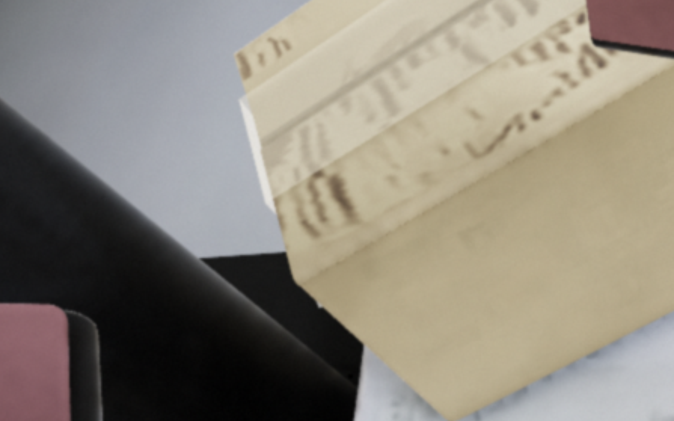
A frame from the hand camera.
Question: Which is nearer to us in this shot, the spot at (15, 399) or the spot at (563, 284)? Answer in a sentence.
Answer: When the spot at (15, 399) and the spot at (563, 284) are compared by distance to the camera, the closer is the spot at (15, 399).

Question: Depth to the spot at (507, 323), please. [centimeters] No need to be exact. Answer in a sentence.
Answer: The depth of the spot at (507, 323) is 25 cm.

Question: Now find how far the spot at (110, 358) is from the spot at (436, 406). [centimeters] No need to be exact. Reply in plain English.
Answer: Straight-line distance, the spot at (436, 406) to the spot at (110, 358): 21 cm.

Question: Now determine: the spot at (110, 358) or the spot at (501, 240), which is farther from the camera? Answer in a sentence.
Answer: Given the spot at (110, 358) and the spot at (501, 240), the farther one from the lens is the spot at (110, 358).

